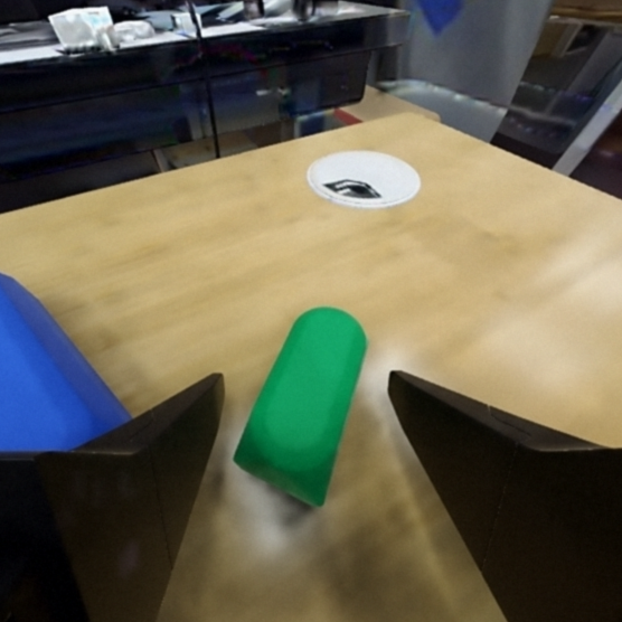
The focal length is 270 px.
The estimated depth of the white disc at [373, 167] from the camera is 24.8 cm.
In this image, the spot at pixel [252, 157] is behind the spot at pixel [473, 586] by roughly 16.6 cm.
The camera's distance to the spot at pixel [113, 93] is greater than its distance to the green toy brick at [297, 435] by 17.5 cm.
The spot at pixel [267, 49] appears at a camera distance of 30.2 cm.
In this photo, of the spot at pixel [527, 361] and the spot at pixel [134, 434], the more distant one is the spot at pixel [527, 361].
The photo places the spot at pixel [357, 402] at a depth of 12.1 cm.
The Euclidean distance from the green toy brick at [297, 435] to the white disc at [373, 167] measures 24.3 cm.
